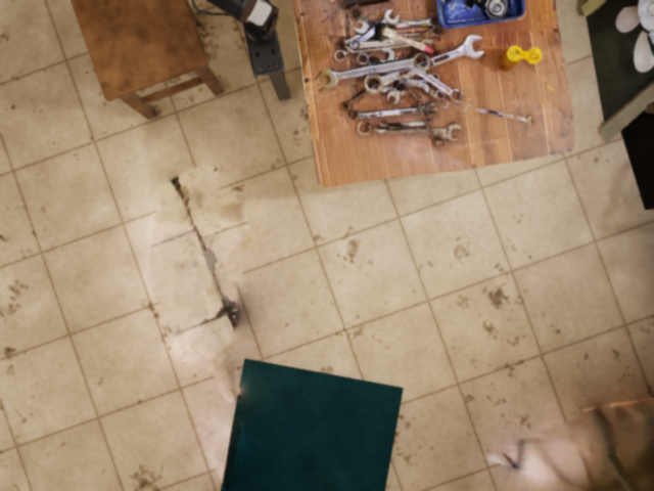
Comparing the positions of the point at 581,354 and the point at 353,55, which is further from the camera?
the point at 581,354

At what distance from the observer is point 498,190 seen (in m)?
2.752

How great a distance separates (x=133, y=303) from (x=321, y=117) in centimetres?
110.7

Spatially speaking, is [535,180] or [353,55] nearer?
[353,55]

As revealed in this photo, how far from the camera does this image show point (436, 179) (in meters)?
2.758

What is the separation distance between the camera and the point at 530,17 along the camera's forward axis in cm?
203.4

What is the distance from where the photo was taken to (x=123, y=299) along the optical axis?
277.5 cm

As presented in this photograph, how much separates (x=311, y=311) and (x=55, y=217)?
940 millimetres

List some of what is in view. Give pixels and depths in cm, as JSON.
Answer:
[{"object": "combination wrench", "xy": [429, 80], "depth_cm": 202.0}, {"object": "stool", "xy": [147, 31], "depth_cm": 232.7}, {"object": "large wrench", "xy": [439, 58], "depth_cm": 201.7}, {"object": "blue parts tray", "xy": [458, 8], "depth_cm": 203.3}, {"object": "squeeze bottle", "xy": [509, 59], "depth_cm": 193.8}]

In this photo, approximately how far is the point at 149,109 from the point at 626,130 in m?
1.602

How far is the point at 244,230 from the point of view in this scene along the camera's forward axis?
9.089 feet

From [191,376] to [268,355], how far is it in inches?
10.76

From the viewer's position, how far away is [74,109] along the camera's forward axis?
9.163 ft

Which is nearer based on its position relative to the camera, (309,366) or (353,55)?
(353,55)

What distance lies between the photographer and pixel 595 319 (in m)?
2.736

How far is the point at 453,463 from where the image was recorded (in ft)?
8.980

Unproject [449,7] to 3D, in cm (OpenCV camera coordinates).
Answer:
(30.8, -59.9, 203.4)

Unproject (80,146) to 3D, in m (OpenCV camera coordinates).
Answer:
(-0.853, -0.341, 2.790)
